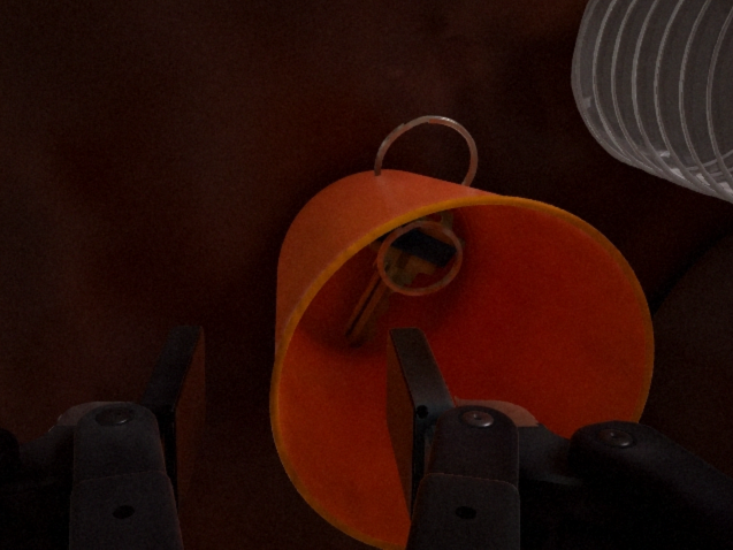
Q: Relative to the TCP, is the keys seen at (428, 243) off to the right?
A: Yes
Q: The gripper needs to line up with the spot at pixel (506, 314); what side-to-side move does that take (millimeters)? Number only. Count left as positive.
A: -55
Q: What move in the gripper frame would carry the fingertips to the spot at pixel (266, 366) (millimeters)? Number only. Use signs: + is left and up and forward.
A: +10, -32, +73
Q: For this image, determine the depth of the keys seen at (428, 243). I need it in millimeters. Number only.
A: 222
